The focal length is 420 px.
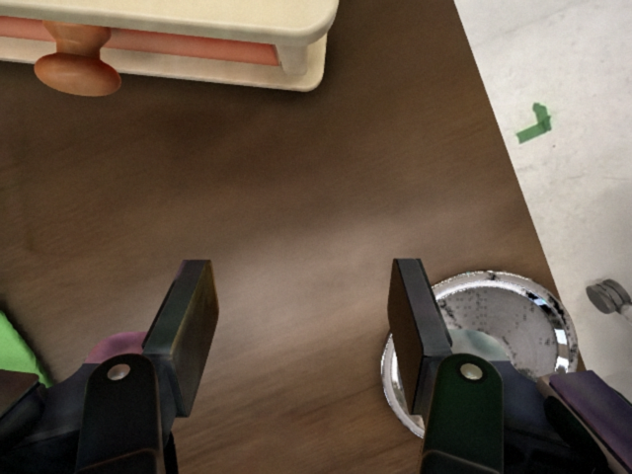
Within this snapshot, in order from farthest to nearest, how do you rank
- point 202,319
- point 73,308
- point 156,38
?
point 73,308 → point 156,38 → point 202,319

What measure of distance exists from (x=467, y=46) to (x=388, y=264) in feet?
0.33

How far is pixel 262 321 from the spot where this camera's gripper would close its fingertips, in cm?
8.5

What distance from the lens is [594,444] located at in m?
0.07

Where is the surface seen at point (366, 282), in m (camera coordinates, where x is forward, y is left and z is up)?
(0.200, -0.024, -0.022)

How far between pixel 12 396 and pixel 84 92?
87 millimetres

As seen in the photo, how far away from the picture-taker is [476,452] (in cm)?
6.5

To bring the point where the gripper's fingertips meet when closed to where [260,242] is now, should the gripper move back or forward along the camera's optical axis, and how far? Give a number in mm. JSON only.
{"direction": "forward", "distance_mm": 68}

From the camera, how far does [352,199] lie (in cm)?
19.1

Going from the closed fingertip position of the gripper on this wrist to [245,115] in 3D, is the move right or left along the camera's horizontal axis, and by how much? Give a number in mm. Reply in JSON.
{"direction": "left", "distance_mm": 27}

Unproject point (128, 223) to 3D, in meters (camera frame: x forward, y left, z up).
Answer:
(0.191, 0.085, 0.006)

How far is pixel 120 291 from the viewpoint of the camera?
19.9 cm

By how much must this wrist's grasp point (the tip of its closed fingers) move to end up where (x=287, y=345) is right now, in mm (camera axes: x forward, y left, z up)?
(80, 10, -40)

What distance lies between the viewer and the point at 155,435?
0.223 feet

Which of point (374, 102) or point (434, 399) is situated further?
point (374, 102)

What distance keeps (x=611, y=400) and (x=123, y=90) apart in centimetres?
19.3

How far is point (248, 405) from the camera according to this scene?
8.41 inches

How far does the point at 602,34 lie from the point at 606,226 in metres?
0.41

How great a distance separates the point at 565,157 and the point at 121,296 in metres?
0.96

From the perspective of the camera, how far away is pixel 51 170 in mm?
185

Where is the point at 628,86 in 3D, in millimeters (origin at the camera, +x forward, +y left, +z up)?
(873, -651, 314)

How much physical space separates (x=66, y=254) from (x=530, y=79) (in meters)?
0.93

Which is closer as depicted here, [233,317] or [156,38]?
[156,38]

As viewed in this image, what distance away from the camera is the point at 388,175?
189 millimetres

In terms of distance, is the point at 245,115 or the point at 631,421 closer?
the point at 631,421

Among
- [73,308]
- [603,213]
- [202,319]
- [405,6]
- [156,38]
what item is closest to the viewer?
[202,319]

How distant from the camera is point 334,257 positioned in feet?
0.65
